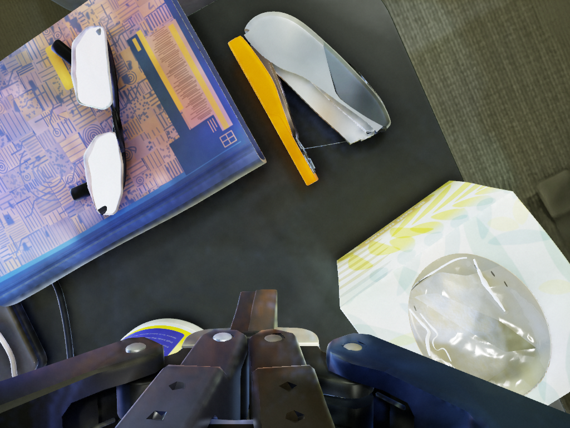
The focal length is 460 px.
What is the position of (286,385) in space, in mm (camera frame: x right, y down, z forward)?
(0, 30, 81)

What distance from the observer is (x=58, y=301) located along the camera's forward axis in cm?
41.3

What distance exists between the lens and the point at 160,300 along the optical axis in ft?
1.339

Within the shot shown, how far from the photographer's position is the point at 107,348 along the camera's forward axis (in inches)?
4.11

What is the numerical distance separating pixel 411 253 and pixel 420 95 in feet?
0.526

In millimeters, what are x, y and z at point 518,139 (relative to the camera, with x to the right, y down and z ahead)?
(532, -169, 1053)

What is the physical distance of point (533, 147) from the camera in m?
1.051

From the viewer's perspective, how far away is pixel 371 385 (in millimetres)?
95

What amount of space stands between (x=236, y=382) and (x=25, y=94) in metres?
0.333

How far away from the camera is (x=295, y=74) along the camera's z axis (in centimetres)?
35.1

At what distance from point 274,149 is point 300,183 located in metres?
0.035

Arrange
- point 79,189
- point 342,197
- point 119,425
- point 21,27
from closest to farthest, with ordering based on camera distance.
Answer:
point 119,425
point 79,189
point 342,197
point 21,27

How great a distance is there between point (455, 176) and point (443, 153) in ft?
0.069

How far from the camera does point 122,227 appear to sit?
1.149 ft

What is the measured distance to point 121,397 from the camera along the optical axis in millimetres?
101

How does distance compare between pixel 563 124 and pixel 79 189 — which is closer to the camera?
pixel 79 189

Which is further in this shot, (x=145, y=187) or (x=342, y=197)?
(x=342, y=197)
